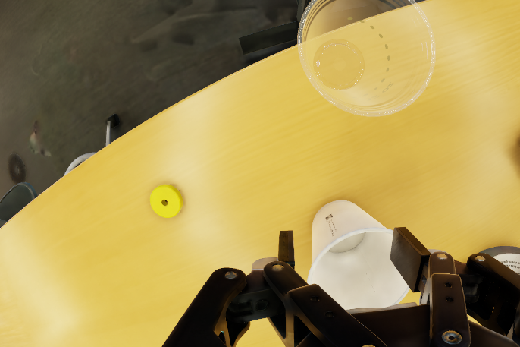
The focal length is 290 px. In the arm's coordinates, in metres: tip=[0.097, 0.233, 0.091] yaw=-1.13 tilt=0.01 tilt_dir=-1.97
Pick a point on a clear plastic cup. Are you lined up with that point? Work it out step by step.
Clear plastic cup: pixel (377, 45)
Where the gripper would land: (315, 179)
Offset right in the picture ~ 0.052 m
Offset up in the picture ~ 0.134 m
Picture right, in the arm's axes = (cos(yaw), sin(yaw)) = (cos(-1.13), sin(-1.13)) = (0.427, -0.904)
Picture up, in the arm's axes = (-sin(yaw), cos(yaw)) = (0.904, 0.427)
Move = offset right * picture right + offset up * picture up = 0.052 * (0.427, -0.904) + 0.134 * (0.904, 0.427) = (0.143, 0.010) m
Target = tip + move = (0.097, 0.233) + (0.143, 0.010) = (0.240, 0.243) m
Distance to move = sqrt(0.143**2 + 0.010**2) = 0.143 m
Lined up (within 0.02 m)? 0.143 >= 0.02, so no
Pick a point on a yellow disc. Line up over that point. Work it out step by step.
Yellow disc: pixel (171, 193)
Where the gripper would land: (315, 179)
Offset right in the picture ~ -0.152 m
Offset up in the picture ~ -0.010 m
Picture right, in the arm's axes = (cos(yaw), sin(yaw)) = (cos(-1.13), sin(-1.13)) = (0.427, -0.904)
Picture up, in the arm's axes = (-sin(yaw), cos(yaw)) = (0.904, 0.427)
Move = offset right * picture right + offset up * picture up = -0.152 * (0.427, -0.904) + (-0.010) * (0.904, 0.427) = (-0.074, 0.133) m
Target = tip + move = (0.097, 0.233) + (-0.074, 0.133) = (0.023, 0.366) m
Distance to move = sqrt((-0.074)**2 + 0.133**2) = 0.152 m
Already lined up (within 0.02 m)? 0.152 >= 0.02, so no
